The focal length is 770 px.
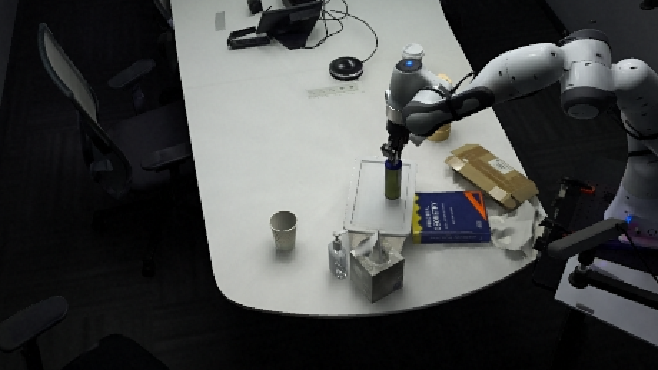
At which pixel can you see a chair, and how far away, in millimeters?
[146,162], 2855 millimeters

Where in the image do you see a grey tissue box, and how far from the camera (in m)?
(375, 287), 2.197 m

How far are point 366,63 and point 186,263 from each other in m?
1.147

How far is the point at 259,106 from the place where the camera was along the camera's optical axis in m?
2.919

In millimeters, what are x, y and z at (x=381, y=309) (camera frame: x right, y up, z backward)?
(151, -360, -2228)

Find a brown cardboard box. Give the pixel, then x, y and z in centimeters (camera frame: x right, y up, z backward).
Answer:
[507,186], at (57.4, -0.5, -248.7)

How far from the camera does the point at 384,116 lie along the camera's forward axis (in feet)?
9.373

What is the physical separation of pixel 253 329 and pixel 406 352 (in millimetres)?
611

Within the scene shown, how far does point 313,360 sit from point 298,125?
2.967ft

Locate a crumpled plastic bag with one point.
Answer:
[515, 227]

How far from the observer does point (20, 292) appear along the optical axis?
321.9 cm

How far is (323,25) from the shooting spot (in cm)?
330.9

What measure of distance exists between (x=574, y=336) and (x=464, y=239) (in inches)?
22.16

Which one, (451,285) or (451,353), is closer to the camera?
(451,285)

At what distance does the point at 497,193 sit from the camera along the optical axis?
2470 mm

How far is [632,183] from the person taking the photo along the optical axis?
2.058m

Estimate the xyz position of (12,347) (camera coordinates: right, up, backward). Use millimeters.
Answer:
(-888, -457, -2145)

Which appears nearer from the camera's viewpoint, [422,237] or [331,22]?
[422,237]

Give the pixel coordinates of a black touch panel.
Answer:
(276, 22)

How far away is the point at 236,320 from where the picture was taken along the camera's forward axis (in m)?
3.087

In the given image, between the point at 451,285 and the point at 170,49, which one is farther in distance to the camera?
the point at 170,49

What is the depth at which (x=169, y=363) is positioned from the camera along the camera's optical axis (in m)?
2.951
